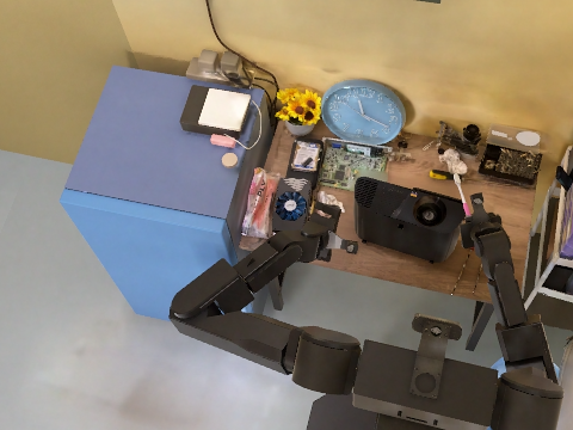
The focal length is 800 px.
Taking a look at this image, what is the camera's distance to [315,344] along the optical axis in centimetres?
156.8

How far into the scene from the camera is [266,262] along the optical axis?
6.034ft

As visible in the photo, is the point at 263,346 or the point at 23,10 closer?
the point at 263,346

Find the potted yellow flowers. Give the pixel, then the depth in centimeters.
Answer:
(299,106), 238.0 centimeters

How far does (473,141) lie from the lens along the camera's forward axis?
2.359 meters

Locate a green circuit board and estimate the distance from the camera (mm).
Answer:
(374,164), 2443 mm

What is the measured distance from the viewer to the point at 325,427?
8.549 ft

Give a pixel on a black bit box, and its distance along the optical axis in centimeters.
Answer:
(516, 140), 235.2 centimeters

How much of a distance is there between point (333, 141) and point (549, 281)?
770 millimetres

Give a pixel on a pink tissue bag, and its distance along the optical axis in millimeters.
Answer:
(253,219), 2325 millimeters

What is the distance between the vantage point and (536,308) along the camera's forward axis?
8.897 ft

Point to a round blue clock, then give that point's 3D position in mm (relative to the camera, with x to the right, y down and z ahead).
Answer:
(365, 111), at (233, -303, 2358)

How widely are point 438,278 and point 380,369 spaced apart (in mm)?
779

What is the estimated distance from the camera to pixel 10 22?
250.6 cm

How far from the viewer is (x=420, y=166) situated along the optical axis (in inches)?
95.82

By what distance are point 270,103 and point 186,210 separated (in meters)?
0.465

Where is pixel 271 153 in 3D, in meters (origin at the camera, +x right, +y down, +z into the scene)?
(-0.046, -0.191, 2.491)

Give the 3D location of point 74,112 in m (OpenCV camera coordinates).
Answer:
(-0.781, -0.376, 2.954)

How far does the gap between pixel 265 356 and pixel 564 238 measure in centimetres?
96.1

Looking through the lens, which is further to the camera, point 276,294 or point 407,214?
point 276,294

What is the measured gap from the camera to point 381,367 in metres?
1.550

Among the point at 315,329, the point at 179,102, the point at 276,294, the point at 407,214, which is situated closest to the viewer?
the point at 315,329

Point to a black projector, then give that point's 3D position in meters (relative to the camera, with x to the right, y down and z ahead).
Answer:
(402,208), at (0.308, -0.017, 2.128)
